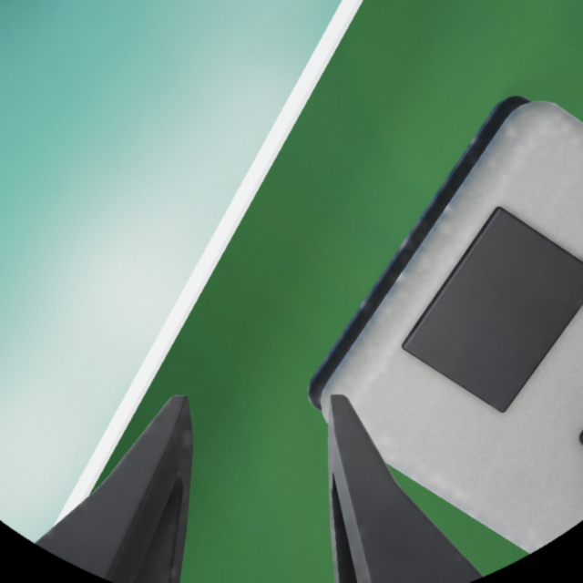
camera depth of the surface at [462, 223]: 809 mm
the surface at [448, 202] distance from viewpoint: 886 mm
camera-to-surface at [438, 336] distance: 815 mm
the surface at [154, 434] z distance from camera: 119 mm
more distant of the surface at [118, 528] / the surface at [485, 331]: the surface at [485, 331]
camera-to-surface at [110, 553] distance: 88 mm
